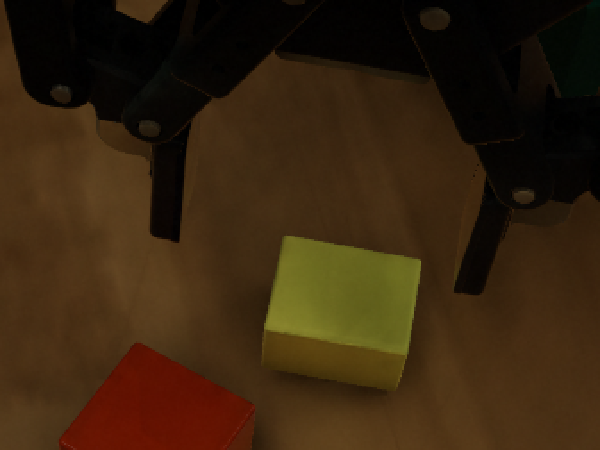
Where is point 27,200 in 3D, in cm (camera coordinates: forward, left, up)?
(47.3, 7.1, 0.6)

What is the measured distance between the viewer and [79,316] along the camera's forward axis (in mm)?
454

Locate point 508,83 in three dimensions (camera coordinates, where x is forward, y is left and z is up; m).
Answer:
(0.343, -0.039, 0.027)

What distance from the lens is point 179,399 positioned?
40.9 cm

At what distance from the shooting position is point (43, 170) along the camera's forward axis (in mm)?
479

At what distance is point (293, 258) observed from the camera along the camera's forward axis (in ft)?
1.425

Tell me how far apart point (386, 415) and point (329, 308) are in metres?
0.035

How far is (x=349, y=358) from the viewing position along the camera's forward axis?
0.430 meters

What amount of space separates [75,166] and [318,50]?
0.149 m

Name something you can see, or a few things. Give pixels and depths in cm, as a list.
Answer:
- yellow block (336, 309): 42.7 cm
- red block (156, 438): 40.3 cm

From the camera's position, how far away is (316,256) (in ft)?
1.428

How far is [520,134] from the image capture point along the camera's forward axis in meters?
0.349

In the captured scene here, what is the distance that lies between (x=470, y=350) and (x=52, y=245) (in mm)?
110

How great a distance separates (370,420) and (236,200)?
0.239 feet

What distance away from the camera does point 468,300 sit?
466 mm
